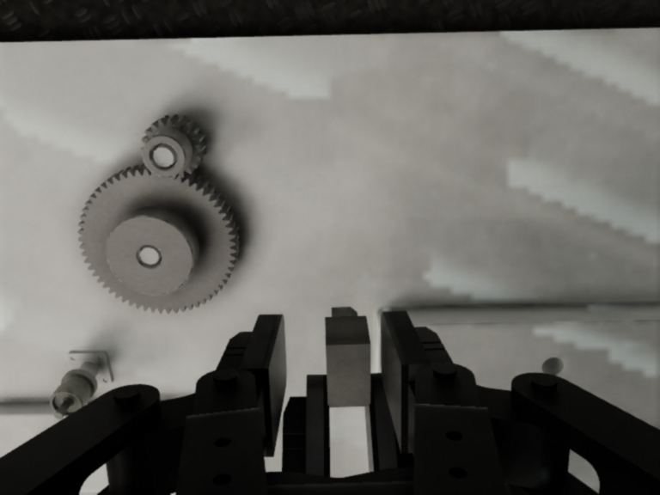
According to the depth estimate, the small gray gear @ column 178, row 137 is 20 centimeters from the camera.
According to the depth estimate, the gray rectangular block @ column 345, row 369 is 16 centimeters from the camera.
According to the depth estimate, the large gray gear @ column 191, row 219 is 22 centimeters from the camera.
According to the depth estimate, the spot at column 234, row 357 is 14 centimeters from the camera.
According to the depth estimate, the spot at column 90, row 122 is 21 centimeters from the camera.
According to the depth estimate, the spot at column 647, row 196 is 22 centimeters from the camera.
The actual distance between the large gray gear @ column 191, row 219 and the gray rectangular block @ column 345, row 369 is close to 9 centimeters.
